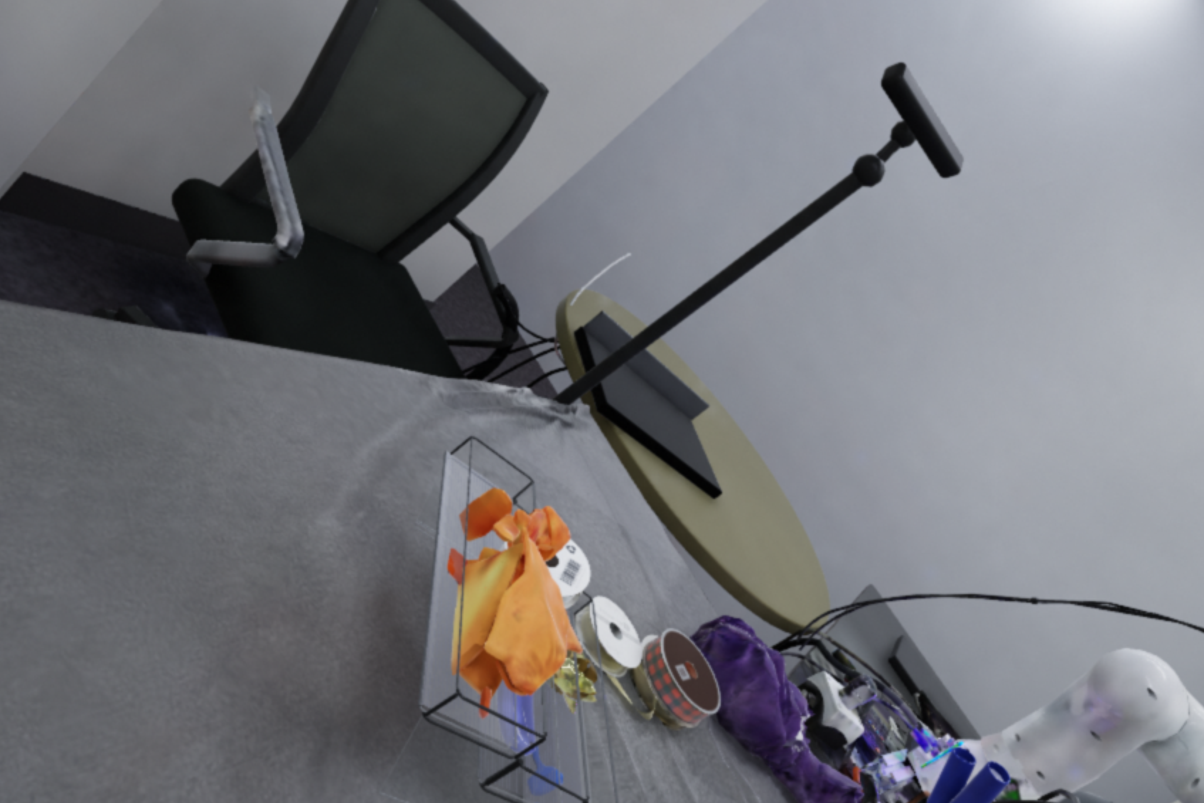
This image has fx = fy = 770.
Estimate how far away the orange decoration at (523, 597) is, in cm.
50.0
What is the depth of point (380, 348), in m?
1.36
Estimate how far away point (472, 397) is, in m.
0.91
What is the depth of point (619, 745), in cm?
70.8
